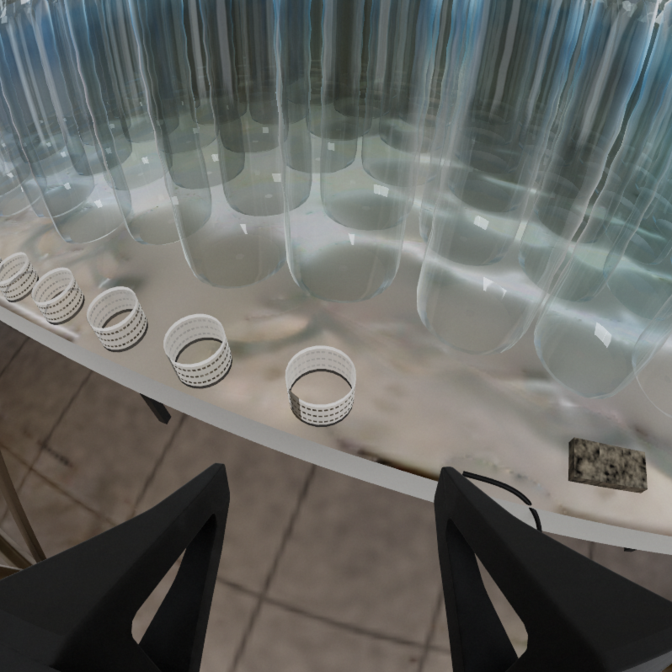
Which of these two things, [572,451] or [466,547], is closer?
[466,547]

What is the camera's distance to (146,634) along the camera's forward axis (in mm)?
74

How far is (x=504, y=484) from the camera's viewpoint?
16.7cm

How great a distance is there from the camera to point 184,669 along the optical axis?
2.73 inches

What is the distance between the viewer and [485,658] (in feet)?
0.231

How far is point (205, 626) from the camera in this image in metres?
0.084

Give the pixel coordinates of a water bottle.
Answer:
(605, 325)

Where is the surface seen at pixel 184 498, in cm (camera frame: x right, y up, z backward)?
(-3.4, -3.6, -8.3)

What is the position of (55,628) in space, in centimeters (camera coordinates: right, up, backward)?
(-3.7, -3.8, -3.5)

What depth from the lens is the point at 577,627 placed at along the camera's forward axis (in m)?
0.038

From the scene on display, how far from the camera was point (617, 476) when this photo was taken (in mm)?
164

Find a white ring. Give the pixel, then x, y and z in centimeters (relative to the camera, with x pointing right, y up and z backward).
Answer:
(11, 282), at (-23.4, 3.8, -22.8)

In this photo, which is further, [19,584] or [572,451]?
[572,451]

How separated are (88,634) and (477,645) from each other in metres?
0.082

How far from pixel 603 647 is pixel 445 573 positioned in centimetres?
6.3

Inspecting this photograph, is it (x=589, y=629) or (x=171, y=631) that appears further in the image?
(x=171, y=631)

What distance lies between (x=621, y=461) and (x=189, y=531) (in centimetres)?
20.2

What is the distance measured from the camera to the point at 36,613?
3.6 centimetres

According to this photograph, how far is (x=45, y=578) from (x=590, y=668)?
78 millimetres
